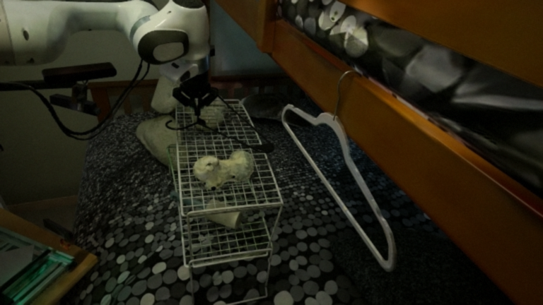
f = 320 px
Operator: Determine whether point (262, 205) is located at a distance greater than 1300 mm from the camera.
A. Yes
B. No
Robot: B
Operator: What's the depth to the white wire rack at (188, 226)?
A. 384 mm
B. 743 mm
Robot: B
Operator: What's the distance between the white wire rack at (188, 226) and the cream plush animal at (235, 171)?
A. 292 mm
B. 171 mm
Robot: B
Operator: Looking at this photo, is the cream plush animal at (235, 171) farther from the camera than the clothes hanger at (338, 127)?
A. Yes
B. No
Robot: A
